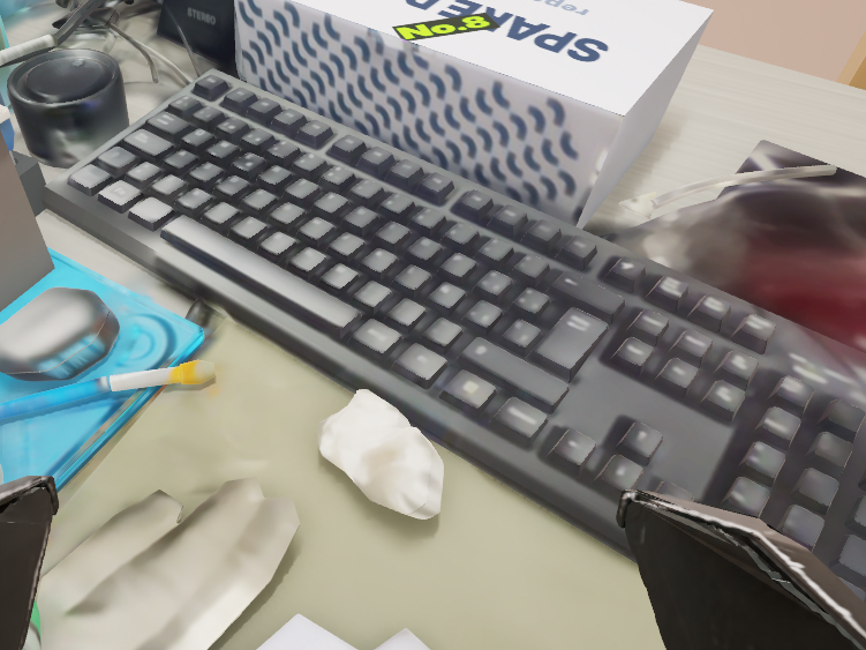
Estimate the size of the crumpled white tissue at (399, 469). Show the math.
Real size ≈ 5.5 cm
Opposite edges: (338, 412), (440, 507)
Size in pixels = √((440 - 338)² + (507 - 412)²) = 139 px
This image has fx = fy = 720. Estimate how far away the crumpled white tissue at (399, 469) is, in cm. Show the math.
Depth = focal length × real size / size in pixels = 720 × 5.5 / 139 = 28.5 cm
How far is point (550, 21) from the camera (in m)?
0.390
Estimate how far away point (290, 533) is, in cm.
26.4
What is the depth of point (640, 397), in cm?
30.6
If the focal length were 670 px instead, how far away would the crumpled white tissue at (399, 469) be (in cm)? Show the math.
Depth = focal length × real size / size in pixels = 670 × 5.5 / 139 = 26.5 cm
